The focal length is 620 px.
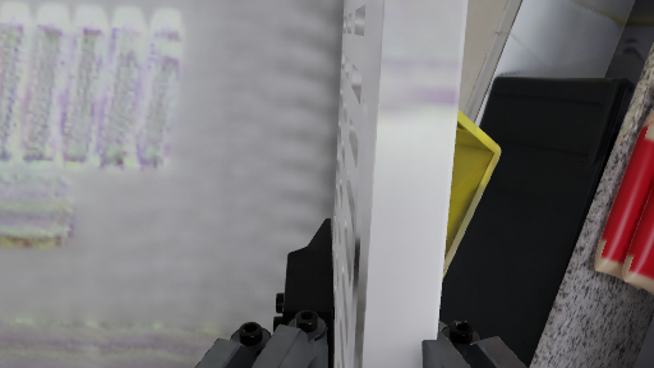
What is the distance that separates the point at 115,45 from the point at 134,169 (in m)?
0.08

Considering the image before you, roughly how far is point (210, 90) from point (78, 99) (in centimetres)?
8.5

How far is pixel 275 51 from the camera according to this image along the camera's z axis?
0.40 meters

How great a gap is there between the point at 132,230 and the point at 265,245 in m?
0.09

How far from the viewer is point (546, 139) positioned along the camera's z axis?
5.977 ft

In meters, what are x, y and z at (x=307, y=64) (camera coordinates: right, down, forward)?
(-0.013, -0.076, 0.398)

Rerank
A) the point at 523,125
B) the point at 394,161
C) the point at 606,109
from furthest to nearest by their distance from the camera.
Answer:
the point at 523,125
the point at 606,109
the point at 394,161

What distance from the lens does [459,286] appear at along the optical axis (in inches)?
76.77

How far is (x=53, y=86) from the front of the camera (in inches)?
15.78

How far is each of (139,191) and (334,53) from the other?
158mm

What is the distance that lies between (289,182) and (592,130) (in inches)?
59.55

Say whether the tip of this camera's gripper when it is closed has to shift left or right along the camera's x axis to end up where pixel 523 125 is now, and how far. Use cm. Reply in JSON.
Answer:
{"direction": "right", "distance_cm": 58.9}

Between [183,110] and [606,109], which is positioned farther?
[606,109]

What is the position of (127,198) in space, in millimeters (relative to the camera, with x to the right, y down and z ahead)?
(-134, 10, 419)

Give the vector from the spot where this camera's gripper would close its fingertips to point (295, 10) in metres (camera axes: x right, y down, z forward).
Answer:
(-0.026, -0.123, 0.179)

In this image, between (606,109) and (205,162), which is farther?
(606,109)

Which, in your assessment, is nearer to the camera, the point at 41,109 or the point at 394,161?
the point at 394,161

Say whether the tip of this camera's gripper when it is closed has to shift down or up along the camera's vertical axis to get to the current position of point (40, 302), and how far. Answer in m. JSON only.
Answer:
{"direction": "down", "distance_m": 0.069}

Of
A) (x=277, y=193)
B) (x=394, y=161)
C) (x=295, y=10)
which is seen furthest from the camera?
(x=277, y=193)

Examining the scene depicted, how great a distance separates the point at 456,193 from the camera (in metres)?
1.20

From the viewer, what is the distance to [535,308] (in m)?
1.74

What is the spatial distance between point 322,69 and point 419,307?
0.950ft

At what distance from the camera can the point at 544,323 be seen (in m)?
1.71

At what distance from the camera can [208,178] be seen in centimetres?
41.6

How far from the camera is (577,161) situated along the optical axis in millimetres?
1732

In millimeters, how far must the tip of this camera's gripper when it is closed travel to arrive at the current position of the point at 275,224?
217

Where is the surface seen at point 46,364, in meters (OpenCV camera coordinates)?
(-0.202, 0.130, 0.449)
